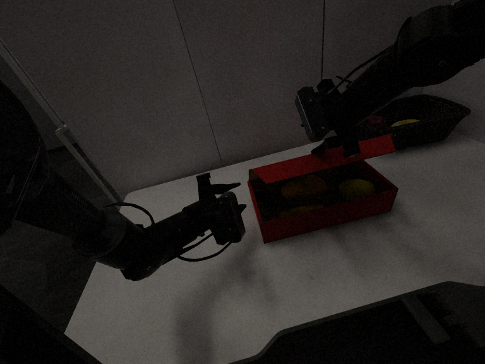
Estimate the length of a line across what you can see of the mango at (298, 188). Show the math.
Actual size ≈ 11.9 cm
Edges: (281, 191), (325, 184)
Apparent size = √((325 − 281)² + (191 − 184)²) = 45 px
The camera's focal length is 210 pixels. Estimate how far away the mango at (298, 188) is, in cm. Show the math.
Distance = focal length × actual size ÷ apparent size = 210 × 11.9 ÷ 45 = 55.5 cm
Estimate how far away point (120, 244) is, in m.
0.235
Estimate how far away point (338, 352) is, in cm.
88.9
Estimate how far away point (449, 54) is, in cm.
20.5
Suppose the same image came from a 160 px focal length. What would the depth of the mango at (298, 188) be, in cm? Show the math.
Distance = focal length × actual size ÷ apparent size = 160 × 11.9 ÷ 45 = 42.3 cm
